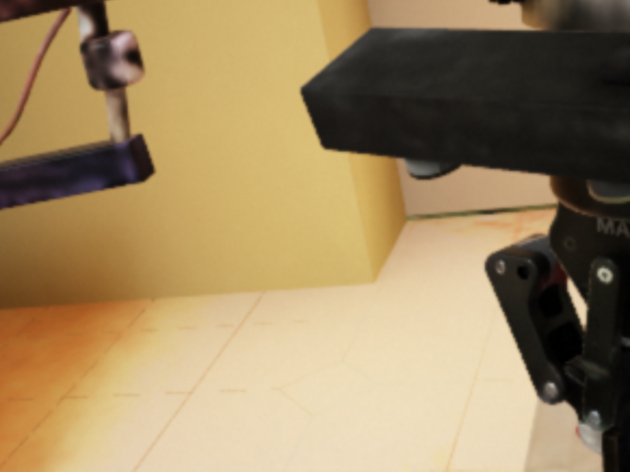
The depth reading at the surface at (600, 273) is 14.3in.
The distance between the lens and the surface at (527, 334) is 15.8in.
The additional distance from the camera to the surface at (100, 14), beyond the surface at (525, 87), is 14.2in.
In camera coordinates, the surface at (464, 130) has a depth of 11.2in.
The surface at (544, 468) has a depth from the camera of 25.9in.
